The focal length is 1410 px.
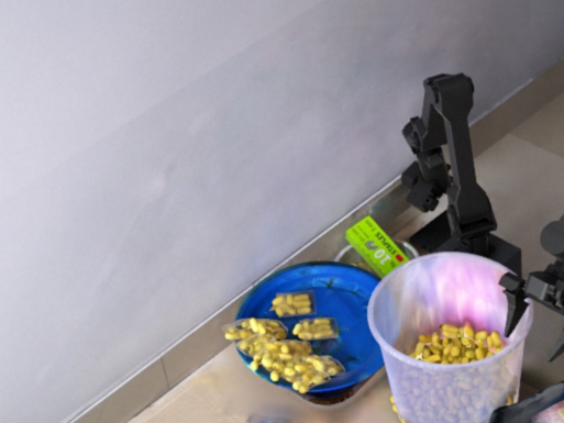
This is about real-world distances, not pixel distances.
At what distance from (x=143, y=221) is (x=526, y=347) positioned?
33.50 inches

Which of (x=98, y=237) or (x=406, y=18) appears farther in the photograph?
(x=406, y=18)

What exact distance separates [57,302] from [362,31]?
86.2 cm

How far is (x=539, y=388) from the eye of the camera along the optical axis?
2866mm

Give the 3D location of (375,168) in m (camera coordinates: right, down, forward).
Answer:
(0.211, -0.097, 3.201)

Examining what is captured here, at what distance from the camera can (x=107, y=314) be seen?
9.104 feet

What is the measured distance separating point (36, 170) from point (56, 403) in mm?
532

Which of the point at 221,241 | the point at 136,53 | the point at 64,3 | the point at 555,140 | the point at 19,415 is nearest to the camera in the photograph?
the point at 64,3

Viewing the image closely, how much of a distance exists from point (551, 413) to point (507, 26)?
1028 mm

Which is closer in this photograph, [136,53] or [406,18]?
[136,53]

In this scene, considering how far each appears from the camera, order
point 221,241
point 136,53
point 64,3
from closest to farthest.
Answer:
1. point 64,3
2. point 136,53
3. point 221,241

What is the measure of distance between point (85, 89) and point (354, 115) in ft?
2.50

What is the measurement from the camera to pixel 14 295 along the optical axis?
2.58 meters

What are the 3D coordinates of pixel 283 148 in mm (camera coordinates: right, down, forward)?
(2, -130, 2944)

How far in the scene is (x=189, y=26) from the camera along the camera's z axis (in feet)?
8.57

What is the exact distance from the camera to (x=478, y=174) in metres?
3.41

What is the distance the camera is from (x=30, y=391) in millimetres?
2712

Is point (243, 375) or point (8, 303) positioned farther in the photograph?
point (243, 375)

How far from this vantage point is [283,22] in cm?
278.5

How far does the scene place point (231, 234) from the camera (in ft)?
9.65

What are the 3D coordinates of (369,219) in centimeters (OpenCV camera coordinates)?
(19.8, 1.7, 318.9)

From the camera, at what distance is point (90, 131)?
2.54 metres

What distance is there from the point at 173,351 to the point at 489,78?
1037 mm
